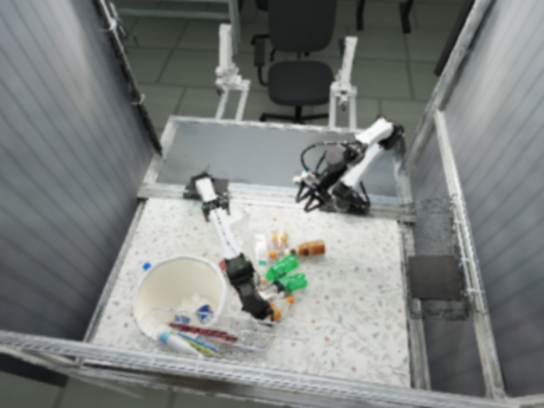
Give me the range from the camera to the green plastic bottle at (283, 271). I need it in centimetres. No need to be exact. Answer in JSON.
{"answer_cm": 125}

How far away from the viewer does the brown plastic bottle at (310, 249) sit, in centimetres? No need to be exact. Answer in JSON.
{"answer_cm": 130}

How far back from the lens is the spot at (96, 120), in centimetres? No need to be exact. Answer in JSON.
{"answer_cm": 117}

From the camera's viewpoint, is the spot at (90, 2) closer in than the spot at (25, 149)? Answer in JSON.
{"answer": false}

